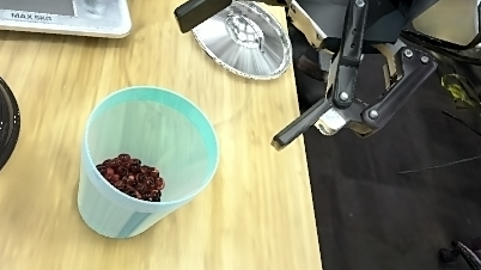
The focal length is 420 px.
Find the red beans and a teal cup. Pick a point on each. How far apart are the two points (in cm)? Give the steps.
Red beans: pixel (121, 167), depth ≈ 28.3 cm
Teal cup: pixel (151, 137), depth ≈ 28.4 cm
Offset in the image plane ≈ 2.8 cm
Depth offset = 28.4 - 28.3 = 0.1 cm
Distance = √(offset in the image plane² + depth offset²) = √(2.8² + 0.1²) = 2.8 cm
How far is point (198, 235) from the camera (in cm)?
30.0
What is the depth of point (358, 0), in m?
0.24
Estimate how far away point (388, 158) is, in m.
1.73
